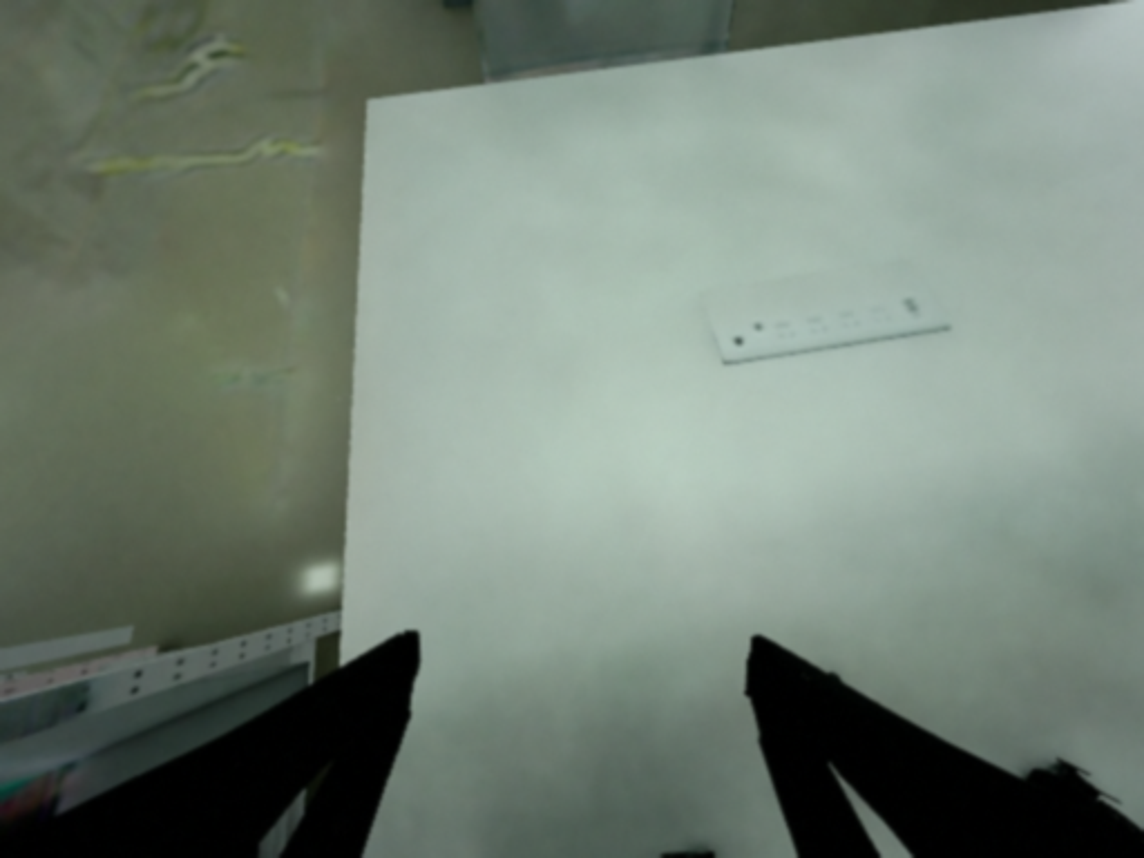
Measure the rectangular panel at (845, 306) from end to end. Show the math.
Real size ≈ 29.6 cm
Endpoints: (710, 328), (931, 293)
Size in the image = √((931 - 710)² + (328 - 293)²) = 224 px
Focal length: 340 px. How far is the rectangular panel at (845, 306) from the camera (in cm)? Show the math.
Depth = focal length × real size / size in the image = 340 × 29.6 / 224 = 44.9 cm
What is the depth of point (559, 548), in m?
0.356
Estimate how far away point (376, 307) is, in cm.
46.2
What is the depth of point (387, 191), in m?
0.534
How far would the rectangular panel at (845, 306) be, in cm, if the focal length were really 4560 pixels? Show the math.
Depth = focal length × real size / size in the image = 4560 × 29.6 / 224 = 602.6 cm
